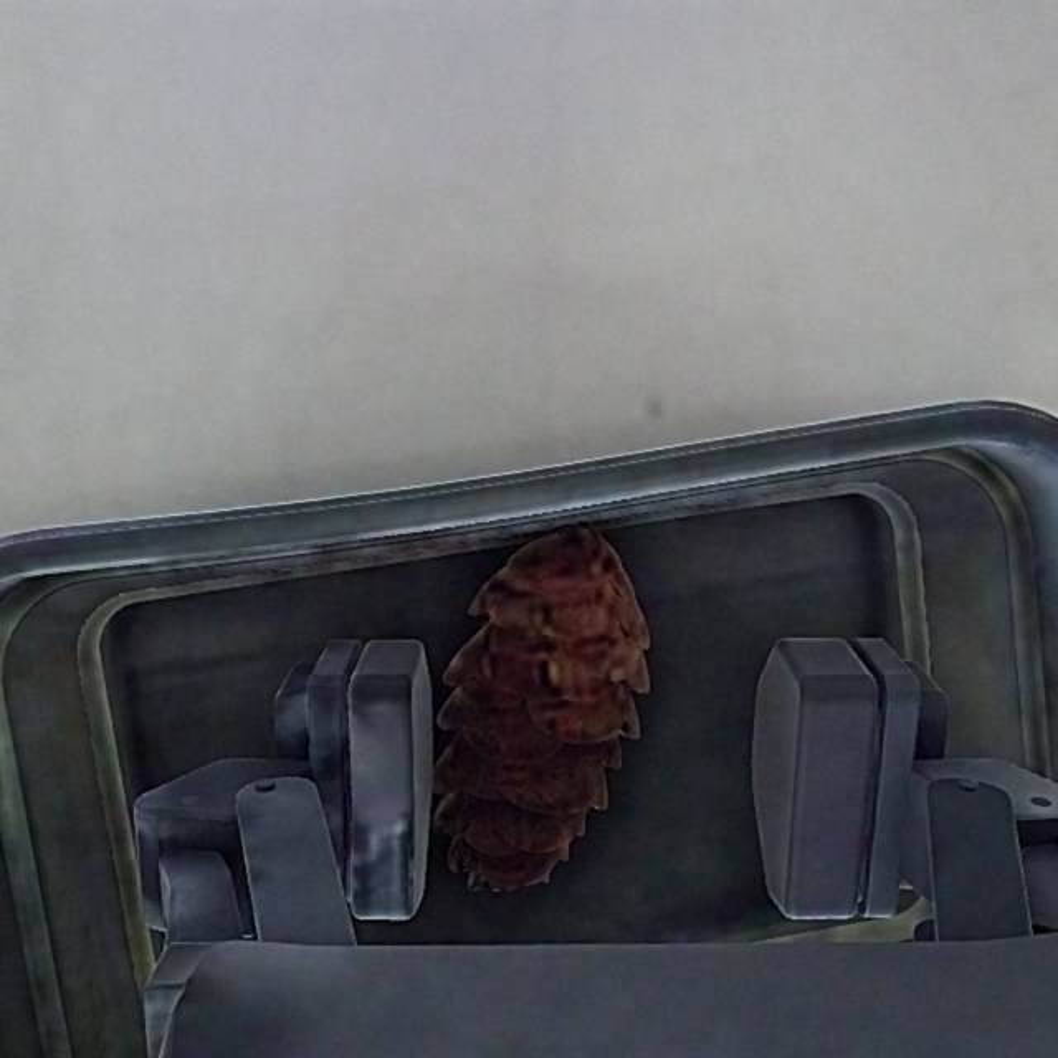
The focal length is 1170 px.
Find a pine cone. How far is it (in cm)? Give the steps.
Position in the image: (544, 721)
Opposite edges: (453, 694), (639, 722)
Apparent size = √((639 − 453)² + (722 − 694)²) = 188 px
True size ≈ 3.2 cm
Depth = focal length × true size ÷ apparent size = 1170 × 3.2 ÷ 188 = 19.9 cm
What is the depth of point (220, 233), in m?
0.21
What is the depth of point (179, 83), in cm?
20.4
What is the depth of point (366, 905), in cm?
16.2
